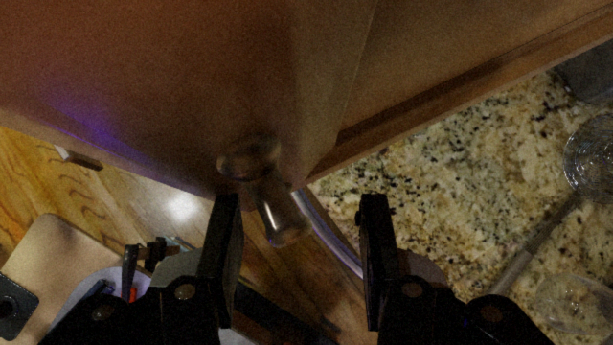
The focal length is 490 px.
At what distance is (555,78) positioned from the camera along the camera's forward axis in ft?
2.579

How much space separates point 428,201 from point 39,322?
0.632 meters

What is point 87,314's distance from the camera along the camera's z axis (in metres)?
0.114

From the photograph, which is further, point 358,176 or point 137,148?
point 358,176

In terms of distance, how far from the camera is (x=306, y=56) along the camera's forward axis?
7.4 cm

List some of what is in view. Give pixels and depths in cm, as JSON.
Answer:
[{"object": "metal wire utensil", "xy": [502, 284], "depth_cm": 72.1}, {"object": "clear drinking glass", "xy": [558, 299], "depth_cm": 65.8}]

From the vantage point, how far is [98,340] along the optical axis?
108mm

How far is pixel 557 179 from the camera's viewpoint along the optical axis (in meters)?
0.764

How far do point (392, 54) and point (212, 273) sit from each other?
7.5 cm

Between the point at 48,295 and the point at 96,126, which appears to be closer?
the point at 96,126

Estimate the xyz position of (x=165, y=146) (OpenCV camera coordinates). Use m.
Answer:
(-0.023, -0.004, 0.082)

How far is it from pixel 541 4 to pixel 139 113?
143 millimetres

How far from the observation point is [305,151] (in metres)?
0.156

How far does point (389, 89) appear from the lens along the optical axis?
0.571ft

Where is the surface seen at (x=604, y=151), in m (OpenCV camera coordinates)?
(0.468, -0.032, 0.770)

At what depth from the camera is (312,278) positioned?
161.7 cm

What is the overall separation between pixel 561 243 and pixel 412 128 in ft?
2.078
